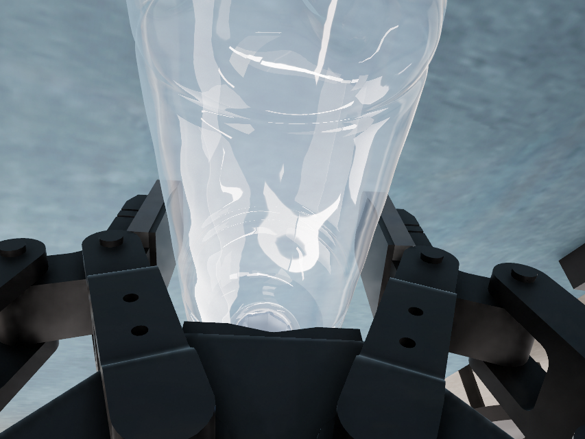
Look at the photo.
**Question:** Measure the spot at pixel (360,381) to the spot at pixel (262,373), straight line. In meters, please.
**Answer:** Approx. 0.018m

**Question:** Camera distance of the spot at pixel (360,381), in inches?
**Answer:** Approx. 2.6in

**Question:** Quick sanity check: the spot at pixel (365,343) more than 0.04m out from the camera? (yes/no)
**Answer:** Yes

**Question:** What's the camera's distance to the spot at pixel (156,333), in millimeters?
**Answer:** Approx. 76mm

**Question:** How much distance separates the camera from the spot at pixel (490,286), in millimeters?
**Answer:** Approx. 112mm

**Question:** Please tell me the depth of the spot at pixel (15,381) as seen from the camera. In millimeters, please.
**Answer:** Approx. 100mm

